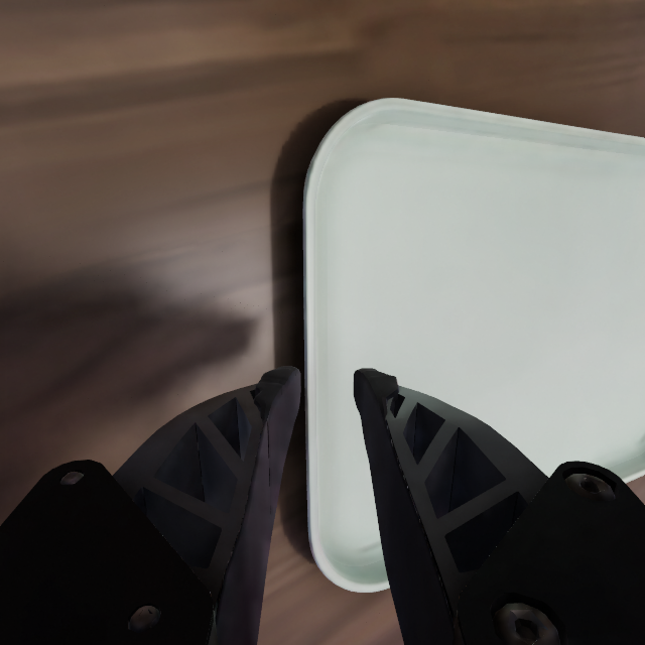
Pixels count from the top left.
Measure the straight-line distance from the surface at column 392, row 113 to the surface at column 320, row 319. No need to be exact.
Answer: Approx. 7 cm.
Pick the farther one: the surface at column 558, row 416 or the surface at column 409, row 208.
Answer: The surface at column 558, row 416.
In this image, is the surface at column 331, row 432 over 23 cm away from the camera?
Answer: No.
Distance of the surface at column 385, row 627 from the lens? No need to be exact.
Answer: Approx. 20 cm.
